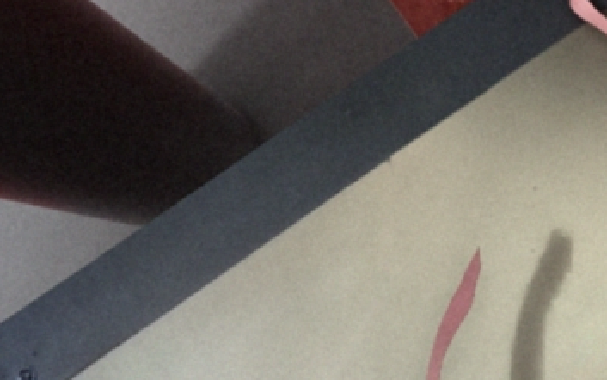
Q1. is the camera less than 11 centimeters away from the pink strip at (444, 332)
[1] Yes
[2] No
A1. [2]

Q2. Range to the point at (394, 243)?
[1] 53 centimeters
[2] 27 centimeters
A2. [2]

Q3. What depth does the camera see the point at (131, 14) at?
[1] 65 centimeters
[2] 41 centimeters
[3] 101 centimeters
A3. [1]

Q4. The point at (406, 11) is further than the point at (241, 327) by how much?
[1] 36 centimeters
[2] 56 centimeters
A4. [2]

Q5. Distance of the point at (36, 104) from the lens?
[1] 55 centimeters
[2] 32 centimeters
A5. [2]

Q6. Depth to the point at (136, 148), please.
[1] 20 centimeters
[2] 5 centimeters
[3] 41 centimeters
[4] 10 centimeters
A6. [3]

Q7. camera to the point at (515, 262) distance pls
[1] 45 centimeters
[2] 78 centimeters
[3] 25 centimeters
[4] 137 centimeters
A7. [3]

